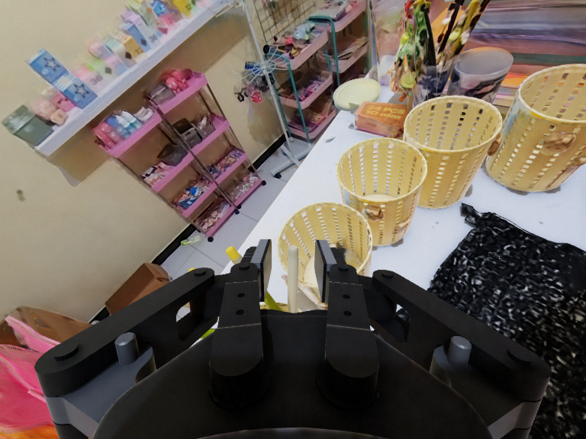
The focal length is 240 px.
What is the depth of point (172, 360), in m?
0.07
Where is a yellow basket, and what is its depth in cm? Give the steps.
Location: (443, 180)
Edges: (445, 96), (466, 191)
Span in pixels = sqrt((466 - 445)^2 + (191 - 96)^2) = 97 px
Real span: about 10.8 cm
Depth = focal length * real span / span in pixels = 240 * 10.8 / 97 = 26.7 cm
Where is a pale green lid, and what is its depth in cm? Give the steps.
Location: (359, 88)
Edges: (335, 103), (379, 83)
Span in pixels = sqrt((379 - 335)^2 + (103 - 83)^2) = 48 px
Real span: about 8.9 cm
Depth = focal length * real span / span in pixels = 240 * 8.9 / 48 = 44.5 cm
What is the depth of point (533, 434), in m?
0.19
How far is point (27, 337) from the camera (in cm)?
16.2
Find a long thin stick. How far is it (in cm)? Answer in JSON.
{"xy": [291, 274], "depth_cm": 16.8}
